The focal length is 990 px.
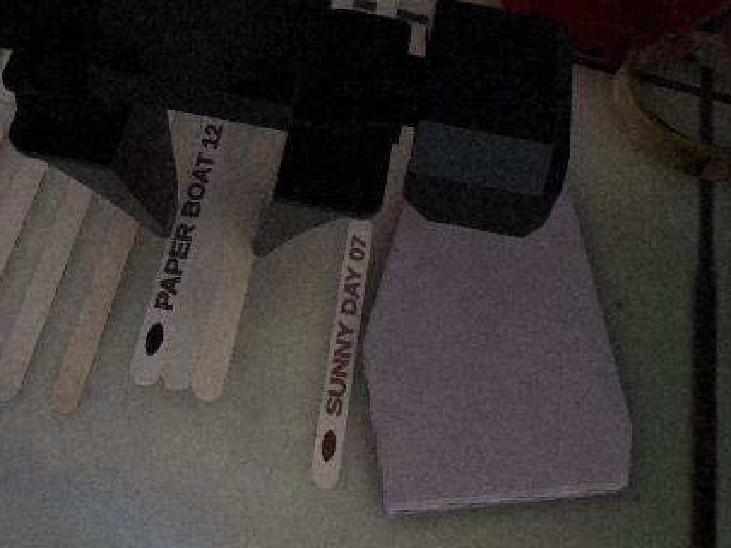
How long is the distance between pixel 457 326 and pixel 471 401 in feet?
0.10

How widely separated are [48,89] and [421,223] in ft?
0.57

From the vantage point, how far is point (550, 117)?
244mm

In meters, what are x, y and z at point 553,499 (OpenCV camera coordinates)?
(0.065, 0.078, 0.344)

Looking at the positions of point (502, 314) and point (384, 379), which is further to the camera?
point (502, 314)

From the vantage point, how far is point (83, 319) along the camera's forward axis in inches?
13.76

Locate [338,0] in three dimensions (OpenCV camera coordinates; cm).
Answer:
(-1.3, -12.6, 45.6)

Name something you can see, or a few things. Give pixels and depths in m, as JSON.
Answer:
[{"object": "loose stick", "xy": [343, 365], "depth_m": 0.356}]

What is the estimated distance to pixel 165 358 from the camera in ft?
0.99

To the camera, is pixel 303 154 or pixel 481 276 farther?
pixel 481 276

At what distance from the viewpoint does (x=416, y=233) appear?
15.02 inches

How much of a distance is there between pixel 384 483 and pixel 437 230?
0.11 m

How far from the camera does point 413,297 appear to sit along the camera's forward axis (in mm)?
366

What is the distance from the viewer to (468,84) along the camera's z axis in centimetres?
24.6

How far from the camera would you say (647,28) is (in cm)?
44.9

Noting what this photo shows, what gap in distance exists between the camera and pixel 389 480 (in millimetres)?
327

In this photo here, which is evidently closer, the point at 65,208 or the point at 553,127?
the point at 553,127

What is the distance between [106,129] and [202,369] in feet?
0.27
